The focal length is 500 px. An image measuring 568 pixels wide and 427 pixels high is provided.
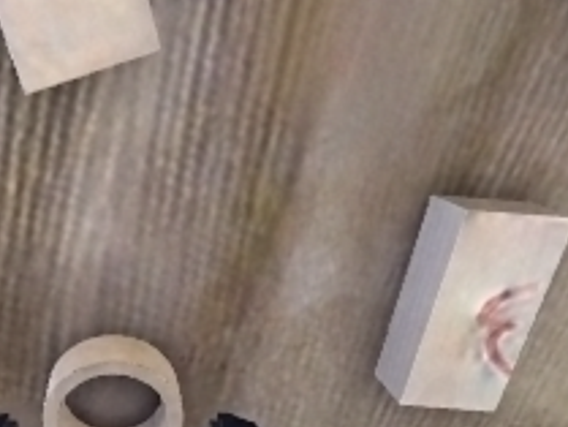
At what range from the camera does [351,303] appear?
0.544 feet

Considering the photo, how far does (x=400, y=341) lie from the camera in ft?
0.54

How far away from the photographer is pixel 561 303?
0.19 m

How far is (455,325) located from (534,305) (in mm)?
21

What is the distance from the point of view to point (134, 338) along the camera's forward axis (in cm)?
14.5

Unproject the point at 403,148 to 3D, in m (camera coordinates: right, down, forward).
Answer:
(0.027, -0.017, 0.156)

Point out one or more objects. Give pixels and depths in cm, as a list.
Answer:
- flat wooden block (474, 341): 16.2 cm

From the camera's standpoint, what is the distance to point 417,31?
0.482 ft

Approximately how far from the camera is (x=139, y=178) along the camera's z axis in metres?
0.13

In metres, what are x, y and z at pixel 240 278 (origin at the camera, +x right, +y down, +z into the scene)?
(-0.016, 0.020, 0.152)

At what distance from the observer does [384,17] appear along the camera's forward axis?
143mm

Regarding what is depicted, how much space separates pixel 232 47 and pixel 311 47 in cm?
2.0

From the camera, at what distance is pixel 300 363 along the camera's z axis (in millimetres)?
167
